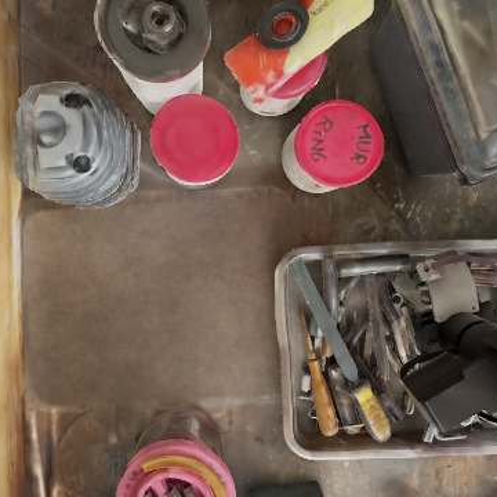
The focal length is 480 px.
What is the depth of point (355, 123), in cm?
58.5
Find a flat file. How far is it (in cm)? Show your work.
Location: (374, 417)
Edge pixels: (295, 259), (385, 440)
Size in the image = √((385 - 295)² + (440 - 259)²) = 202 px
Actual size ≈ 27.2 cm
Depth = focal length · actual size / size in the image = 480 · 27.2 / 202 = 64.6 cm
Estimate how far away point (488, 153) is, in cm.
49.8
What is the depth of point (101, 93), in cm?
53.1
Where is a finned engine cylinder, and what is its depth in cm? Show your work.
Location: (80, 167)
Edge pixels: (12, 141), (140, 148)
Size in the image = √((140 - 12)² + (148 - 141)²) = 128 px
Actual size ≈ 14.5 cm
Depth = focal length · actual size / size in the image = 480 · 14.5 / 128 = 54.4 cm
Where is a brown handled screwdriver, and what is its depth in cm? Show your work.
Location: (323, 398)
Edge pixels: (298, 303), (331, 434)
Size in the image = √((331 - 298)² + (434 - 303)²) = 135 px
Actual size ≈ 18.3 cm
Depth = focal length · actual size / size in the image = 480 · 18.3 / 135 = 65.1 cm
